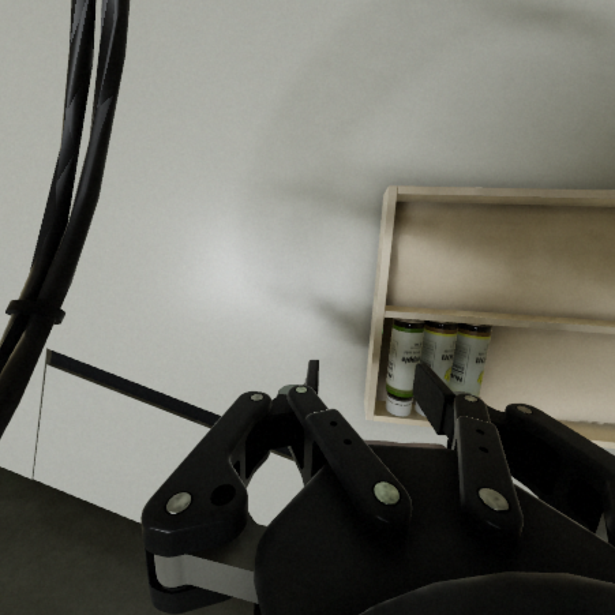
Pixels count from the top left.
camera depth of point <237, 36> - 7.8 in.
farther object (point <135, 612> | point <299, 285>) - Point <135, 612>.
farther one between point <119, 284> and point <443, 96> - Point <119, 284>.
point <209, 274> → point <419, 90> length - 8.5 in.
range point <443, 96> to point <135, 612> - 21.8 in.
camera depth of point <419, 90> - 7.3 in.
